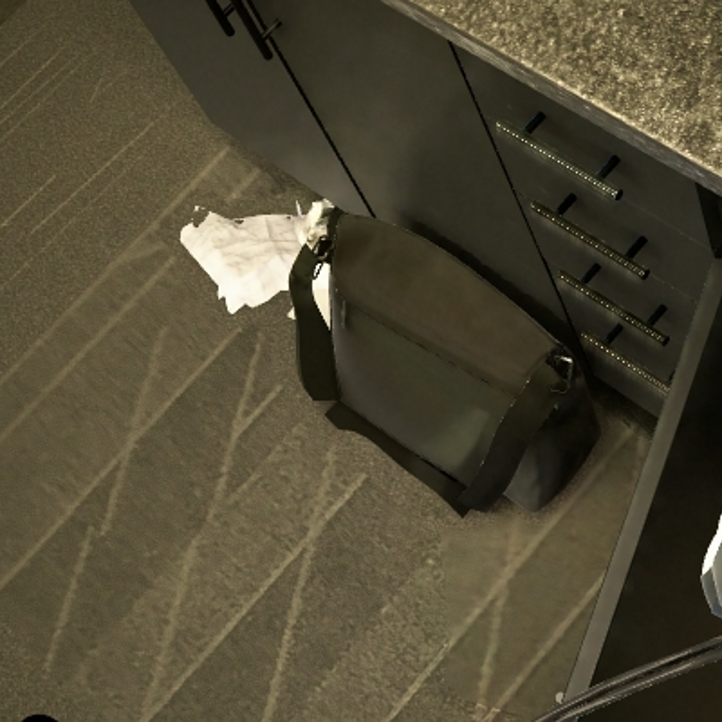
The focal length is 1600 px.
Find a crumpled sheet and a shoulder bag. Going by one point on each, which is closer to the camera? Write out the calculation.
Crumpled sheet: at (219, 242), depth ≈ 251.6 cm
Shoulder bag: at (486, 358), depth ≈ 203.3 cm
Depths: 203.3 < 251.6
Closer: shoulder bag
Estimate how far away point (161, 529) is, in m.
2.307
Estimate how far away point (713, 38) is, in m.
1.392
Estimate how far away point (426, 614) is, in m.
2.146
